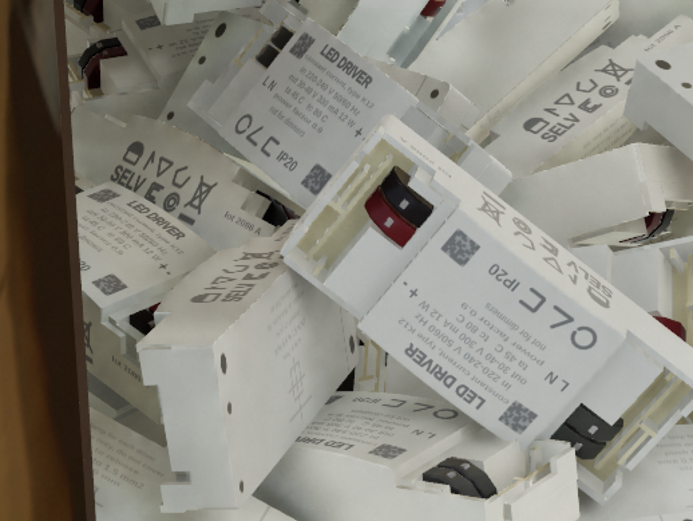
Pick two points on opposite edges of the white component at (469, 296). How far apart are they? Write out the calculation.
Real size ≈ 9.3 cm
Edge pixels: (326, 185), (658, 442)
Apparent size = √((658 - 326)² + (442 - 185)²) = 420 px
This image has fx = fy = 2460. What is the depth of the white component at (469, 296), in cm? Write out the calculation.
Depth = focal length · real size / apparent size = 2460 · 9.3 / 420 = 54.5 cm
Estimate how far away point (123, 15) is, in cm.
71.2
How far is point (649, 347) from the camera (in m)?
0.533
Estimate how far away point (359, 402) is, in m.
0.564
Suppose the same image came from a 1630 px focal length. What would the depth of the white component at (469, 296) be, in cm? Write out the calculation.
Depth = focal length · real size / apparent size = 1630 · 9.3 / 420 = 36.1 cm
